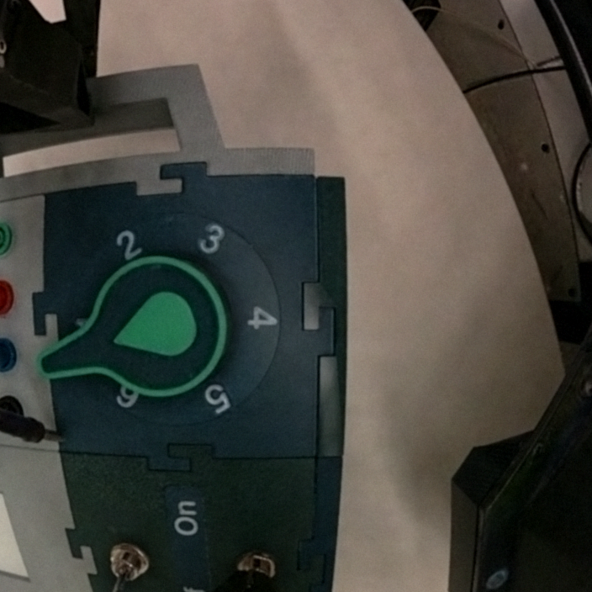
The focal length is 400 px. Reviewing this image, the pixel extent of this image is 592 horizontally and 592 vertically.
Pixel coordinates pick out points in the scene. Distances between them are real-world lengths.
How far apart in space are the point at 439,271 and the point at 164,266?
0.16 metres

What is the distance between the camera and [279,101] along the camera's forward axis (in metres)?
0.21

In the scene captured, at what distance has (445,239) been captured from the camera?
0.730 ft

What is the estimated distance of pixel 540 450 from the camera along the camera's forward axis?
0.391ft

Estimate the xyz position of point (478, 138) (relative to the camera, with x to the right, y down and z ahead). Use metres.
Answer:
(0.116, -0.103, 0.224)

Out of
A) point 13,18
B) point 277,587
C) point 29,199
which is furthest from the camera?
point 29,199

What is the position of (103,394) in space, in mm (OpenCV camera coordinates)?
(-69, 35, 129)

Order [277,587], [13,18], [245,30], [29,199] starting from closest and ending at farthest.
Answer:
[13,18] → [277,587] → [29,199] → [245,30]

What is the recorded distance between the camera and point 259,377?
134 mm

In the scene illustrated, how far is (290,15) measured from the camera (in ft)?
0.70

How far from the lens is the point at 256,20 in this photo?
0.697 feet

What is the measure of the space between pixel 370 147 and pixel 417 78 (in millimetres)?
63

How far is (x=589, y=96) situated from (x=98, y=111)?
0.32 meters

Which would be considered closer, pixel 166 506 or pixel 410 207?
pixel 166 506

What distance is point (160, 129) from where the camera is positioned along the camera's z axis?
15.8 cm

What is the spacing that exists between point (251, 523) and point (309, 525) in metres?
0.02

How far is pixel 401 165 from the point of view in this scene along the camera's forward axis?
0.722 ft

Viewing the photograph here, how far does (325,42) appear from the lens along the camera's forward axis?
216mm

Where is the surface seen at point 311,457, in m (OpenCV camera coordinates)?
(0.006, 0.058, 0.136)

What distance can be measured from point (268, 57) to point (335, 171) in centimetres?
8.4

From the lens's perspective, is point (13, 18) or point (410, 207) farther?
point (410, 207)

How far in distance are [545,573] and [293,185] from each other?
6.50 inches
